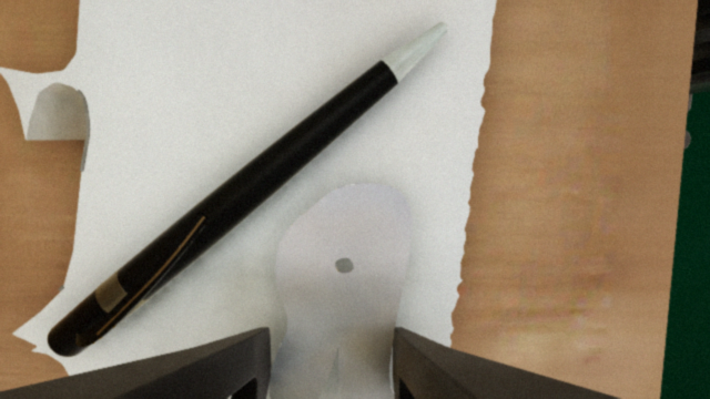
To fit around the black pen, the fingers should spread 1.1 cm.
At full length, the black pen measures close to 14.5 cm.
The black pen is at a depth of 10.4 cm.
